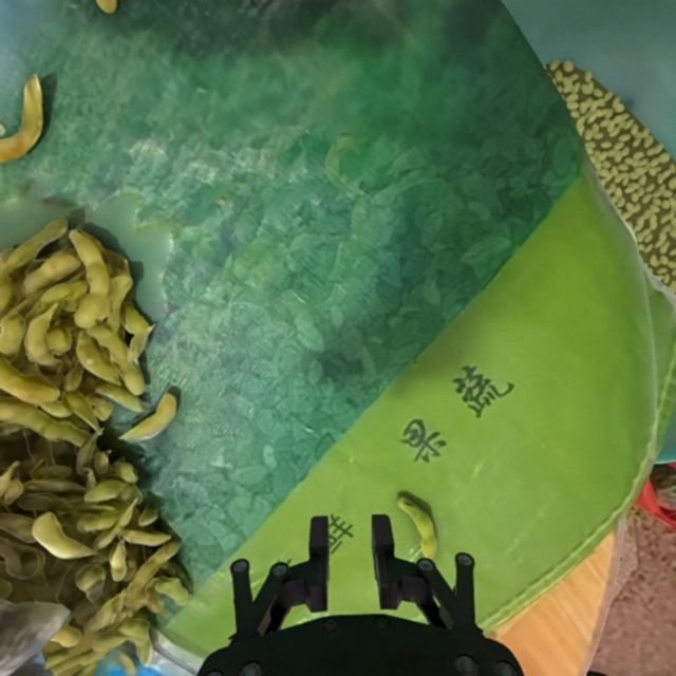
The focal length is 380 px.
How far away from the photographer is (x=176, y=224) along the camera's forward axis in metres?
0.22

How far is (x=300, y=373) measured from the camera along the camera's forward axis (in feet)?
0.78

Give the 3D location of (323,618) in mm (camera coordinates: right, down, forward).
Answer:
(-5, 89, 120)

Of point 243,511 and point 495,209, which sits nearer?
point 495,209

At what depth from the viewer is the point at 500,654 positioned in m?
0.11

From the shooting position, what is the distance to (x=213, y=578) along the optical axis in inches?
10.91

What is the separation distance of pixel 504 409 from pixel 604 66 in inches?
16.18

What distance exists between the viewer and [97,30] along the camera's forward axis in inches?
7.69

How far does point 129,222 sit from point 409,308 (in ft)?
0.56

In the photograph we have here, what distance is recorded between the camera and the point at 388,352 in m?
0.24

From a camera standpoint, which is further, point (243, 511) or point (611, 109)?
point (611, 109)

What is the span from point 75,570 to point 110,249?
20.5 centimetres

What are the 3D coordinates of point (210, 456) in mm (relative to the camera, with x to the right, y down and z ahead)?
(-85, 80, 254)

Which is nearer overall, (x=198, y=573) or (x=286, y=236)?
(x=286, y=236)

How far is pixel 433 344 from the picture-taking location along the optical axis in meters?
0.24

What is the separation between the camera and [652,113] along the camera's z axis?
0.42 metres

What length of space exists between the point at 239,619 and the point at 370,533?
16.7 cm
